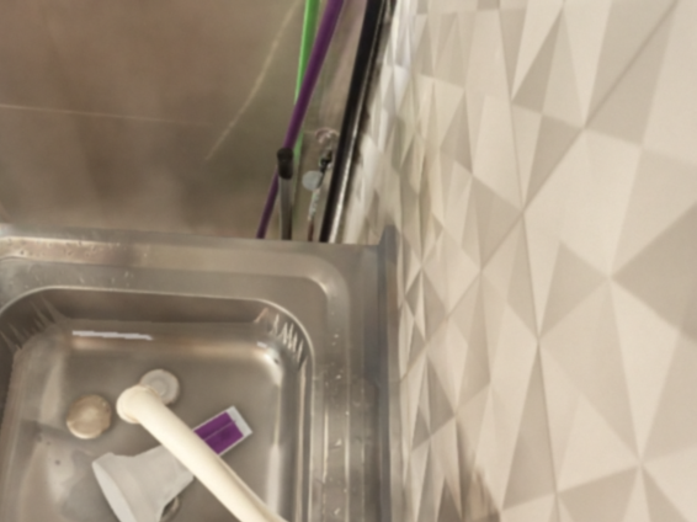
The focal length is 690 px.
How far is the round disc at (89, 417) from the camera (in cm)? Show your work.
True span: about 5.8 cm
Opposite edges: (66, 417), (112, 417)
Span in the image = 112 - 66 = 46 px
Distance from the camera = focal length * true span / span in the image = 690 * 5.8 / 46 = 87.0 cm
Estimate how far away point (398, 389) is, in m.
0.76
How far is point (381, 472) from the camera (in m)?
0.78
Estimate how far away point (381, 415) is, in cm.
80.2
